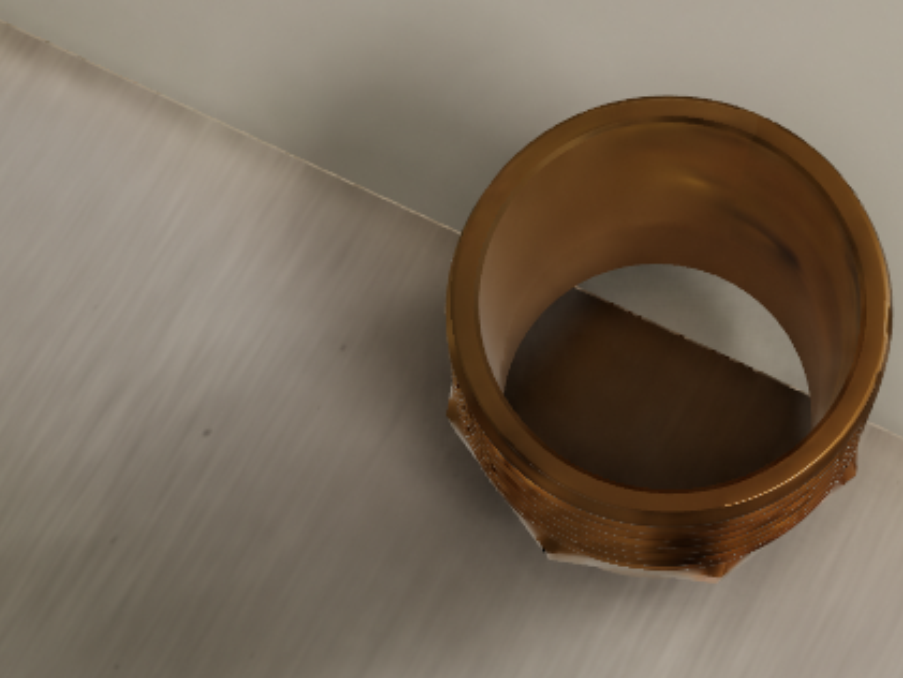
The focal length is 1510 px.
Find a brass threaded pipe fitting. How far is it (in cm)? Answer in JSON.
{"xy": [676, 211], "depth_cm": 12.6}
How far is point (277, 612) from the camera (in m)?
0.136
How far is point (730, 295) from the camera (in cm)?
15.5
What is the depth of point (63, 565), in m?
0.137
